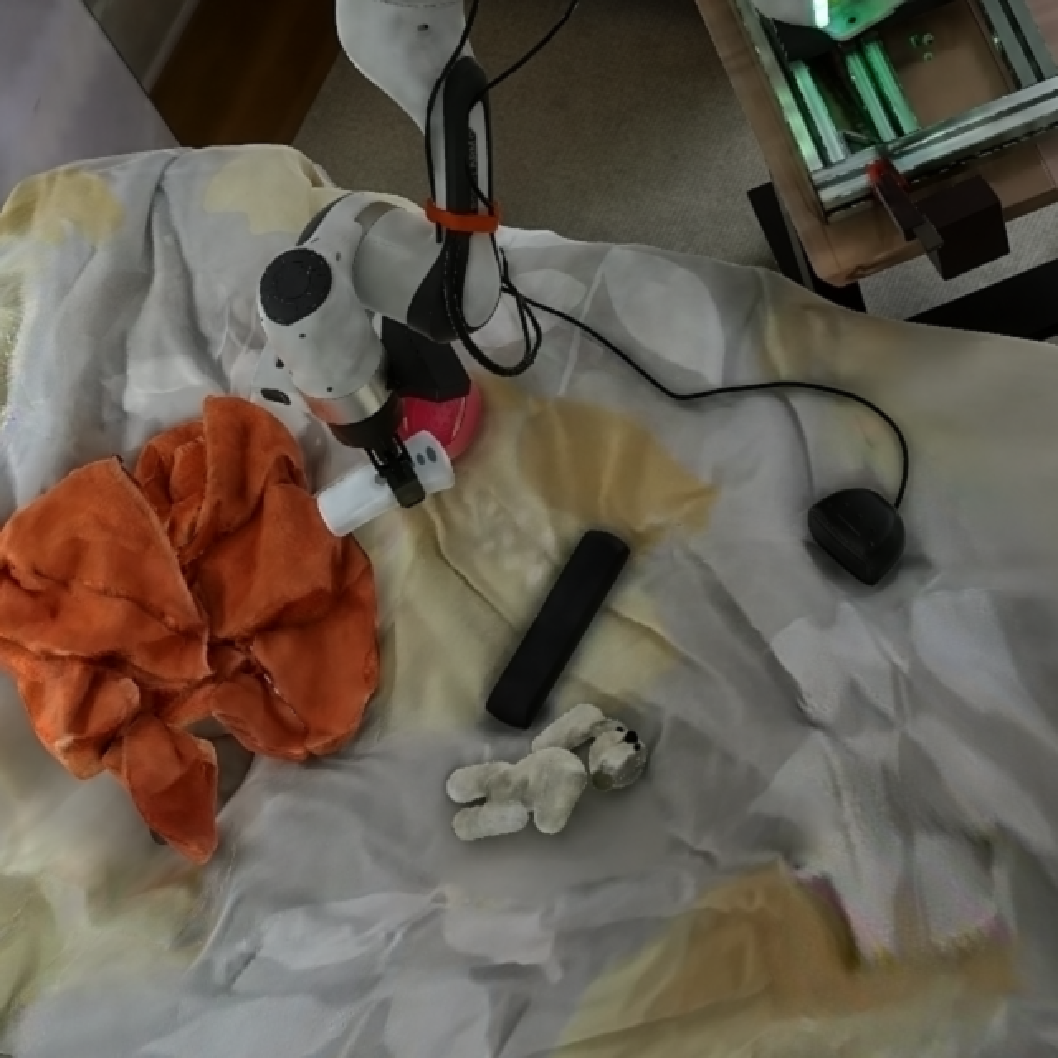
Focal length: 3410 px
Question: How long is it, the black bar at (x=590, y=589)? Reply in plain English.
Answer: Judging from the image, the black bar at (x=590, y=589) is about 0.7 ft long.

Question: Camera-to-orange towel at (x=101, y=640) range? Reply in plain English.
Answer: From the viewpoint of this photo, the orange towel at (x=101, y=640) is 10.9 ft away.

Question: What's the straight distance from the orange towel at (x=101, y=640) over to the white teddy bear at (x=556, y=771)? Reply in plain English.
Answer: Measured in 3D, the distance from the orange towel at (x=101, y=640) to the white teddy bear at (x=556, y=771) is 1.6 ft.

